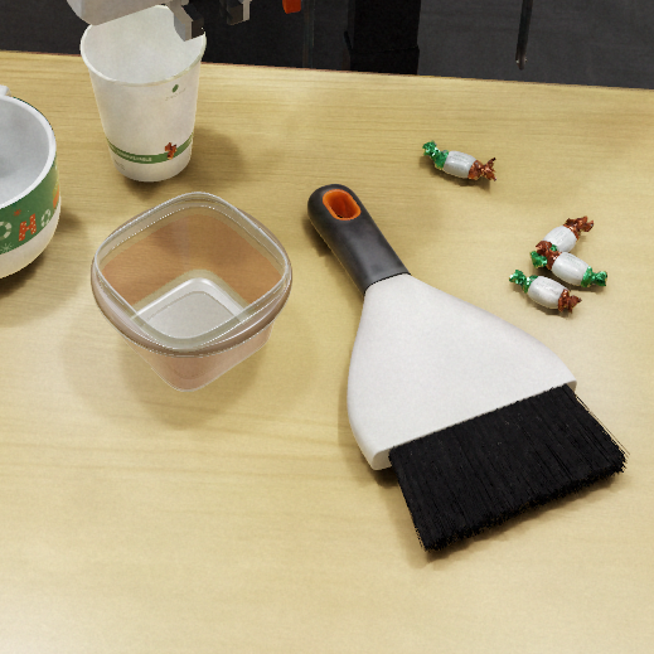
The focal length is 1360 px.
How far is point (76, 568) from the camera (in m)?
0.805
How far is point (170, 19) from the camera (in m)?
0.990
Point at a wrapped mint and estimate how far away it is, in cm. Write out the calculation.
Position in the image: (458, 159)
Edges: (423, 152), (494, 172)
Size in the image = sqrt((494 - 423)**2 + (172 - 152)**2) = 74 px
Physical size ~ 5.5 cm
Distance from the camera = focal length * physical size / size in the image = 1360 * 5.5 / 74 = 101.1 cm
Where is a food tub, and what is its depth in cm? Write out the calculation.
Position in the image: (172, 285)
Edges: (132, 217), (259, 350)
Size in the image = sqrt((259 - 132)**2 + (350 - 217)**2) = 184 px
Physical size ~ 12.0 cm
Distance from the camera = focal length * physical size / size in the image = 1360 * 12.0 / 184 = 88.7 cm
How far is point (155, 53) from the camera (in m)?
1.014
